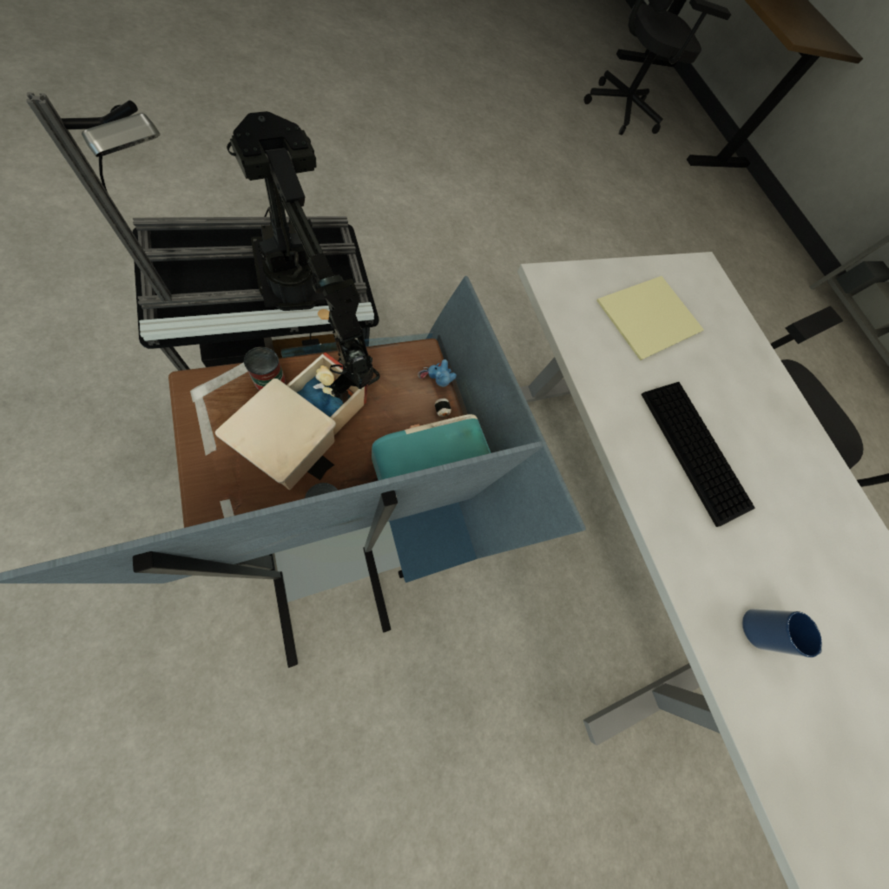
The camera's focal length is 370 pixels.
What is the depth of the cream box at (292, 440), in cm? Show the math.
Real span ≈ 20.0 cm
Edge pixels: (244, 404), (329, 468)
Span in pixels = √((329 − 244)² + (468 − 404)²) = 106 px
Distance from the camera = focal length × real span / span in pixels = 370 × 20.0 / 106 = 69.8 cm
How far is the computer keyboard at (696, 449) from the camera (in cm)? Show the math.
Real span ≈ 35.5 cm
Edge pixels: (661, 386), (736, 518)
Span in pixels = √((736 − 661)² + (518 − 386)²) = 152 px
Distance from the camera = focal length × real span / span in pixels = 370 × 35.5 / 152 = 86.4 cm
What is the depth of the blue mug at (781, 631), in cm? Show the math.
Real span ≈ 8.1 cm
Edge pixels: (780, 652), (784, 610)
Span in pixels = √((784 − 780)² + (652 − 610)²) = 42 px
Distance from the camera = focal length × real span / span in pixels = 370 × 8.1 / 42 = 71.4 cm
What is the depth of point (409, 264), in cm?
186.9
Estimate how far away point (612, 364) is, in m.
0.97
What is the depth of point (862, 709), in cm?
78.9
